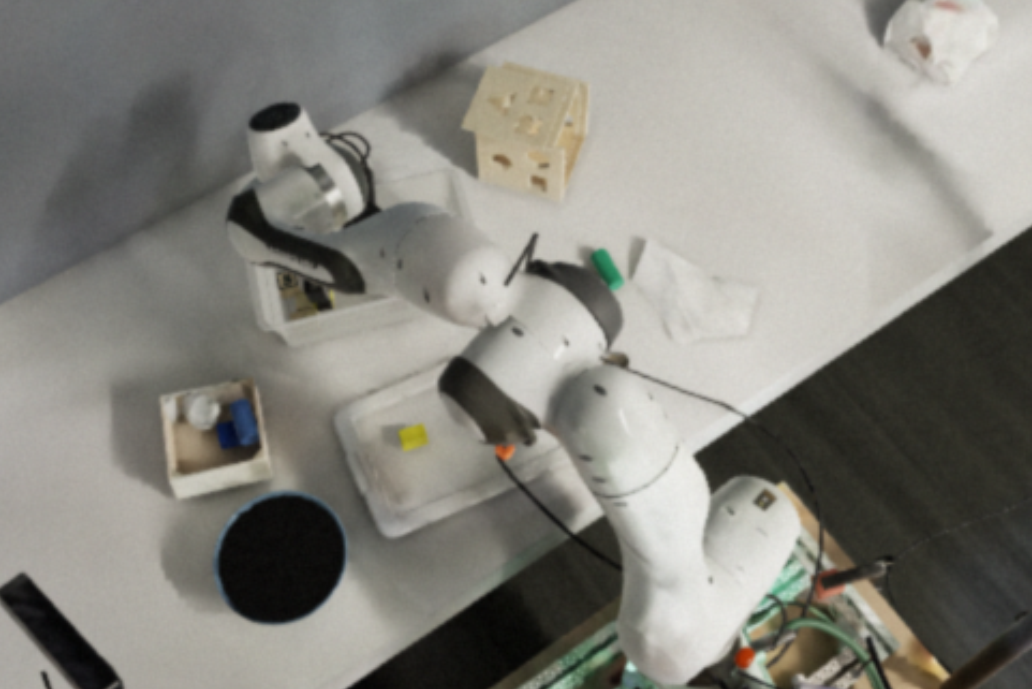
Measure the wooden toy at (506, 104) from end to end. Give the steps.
Physical span ≈ 13.1 cm
Edges: (474, 96), (555, 117)
Apparent span = √((555 − 474)² + (117 − 96)²) = 84 px
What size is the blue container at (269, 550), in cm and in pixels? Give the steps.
Physical span ≈ 17.4 cm
Edges: (230, 607), (330, 507)
Apparent span = √((330 − 230)² + (607 − 507)²) = 141 px
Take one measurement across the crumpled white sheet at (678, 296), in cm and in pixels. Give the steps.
Physical span ≈ 18.6 cm
Edges: (632, 275), (746, 329)
Apparent span = √((746 − 632)² + (329 − 275)²) = 126 px
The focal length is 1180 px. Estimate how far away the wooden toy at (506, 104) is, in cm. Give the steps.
Depth = focal length × physical span / apparent span = 1180 × 13.1 / 84 = 184.0 cm
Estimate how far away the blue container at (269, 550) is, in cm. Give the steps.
Depth = focal length × physical span / apparent span = 1180 × 17.4 / 141 = 145.6 cm
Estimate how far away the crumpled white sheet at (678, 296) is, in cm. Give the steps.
Depth = focal length × physical span / apparent span = 1180 × 18.6 / 126 = 174.2 cm
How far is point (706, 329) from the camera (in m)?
1.74
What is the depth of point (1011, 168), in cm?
188.2
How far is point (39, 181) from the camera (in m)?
1.67
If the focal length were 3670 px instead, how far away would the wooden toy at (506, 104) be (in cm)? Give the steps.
Depth = focal length × physical span / apparent span = 3670 × 13.1 / 84 = 572.3 cm
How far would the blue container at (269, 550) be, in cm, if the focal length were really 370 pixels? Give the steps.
Depth = focal length × physical span / apparent span = 370 × 17.4 / 141 = 45.7 cm
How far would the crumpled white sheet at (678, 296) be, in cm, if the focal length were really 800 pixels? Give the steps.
Depth = focal length × physical span / apparent span = 800 × 18.6 / 126 = 118.1 cm
